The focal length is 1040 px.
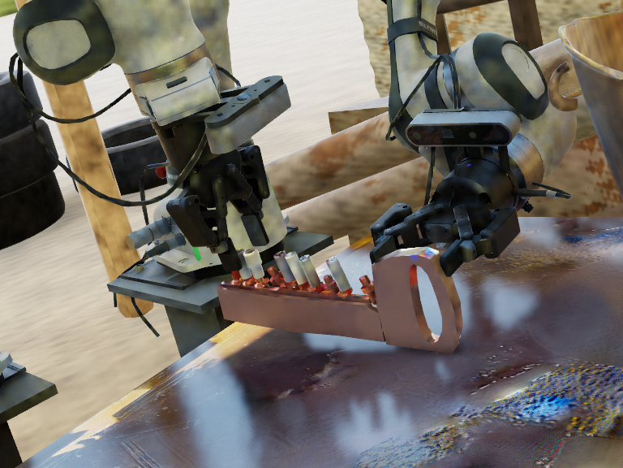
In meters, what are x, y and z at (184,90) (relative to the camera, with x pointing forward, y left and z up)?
(0.980, 0.120, 0.135)

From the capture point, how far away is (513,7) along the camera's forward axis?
187.5 cm

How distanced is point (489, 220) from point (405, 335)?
142mm

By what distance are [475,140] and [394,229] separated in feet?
0.403

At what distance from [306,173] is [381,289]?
581mm

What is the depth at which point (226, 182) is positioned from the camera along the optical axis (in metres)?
1.091

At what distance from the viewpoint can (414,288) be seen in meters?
1.005

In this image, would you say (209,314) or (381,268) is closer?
(381,268)

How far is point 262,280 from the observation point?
3.695ft

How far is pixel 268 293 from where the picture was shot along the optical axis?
1124 mm

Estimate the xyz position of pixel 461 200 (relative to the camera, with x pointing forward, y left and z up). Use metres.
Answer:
(1.071, -0.155, 0.035)

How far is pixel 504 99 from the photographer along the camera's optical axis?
1132mm

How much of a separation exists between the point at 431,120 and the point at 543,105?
0.505ft

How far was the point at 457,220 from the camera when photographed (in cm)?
102.1

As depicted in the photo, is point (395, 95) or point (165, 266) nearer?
point (395, 95)

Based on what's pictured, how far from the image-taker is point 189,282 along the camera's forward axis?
138.0 cm
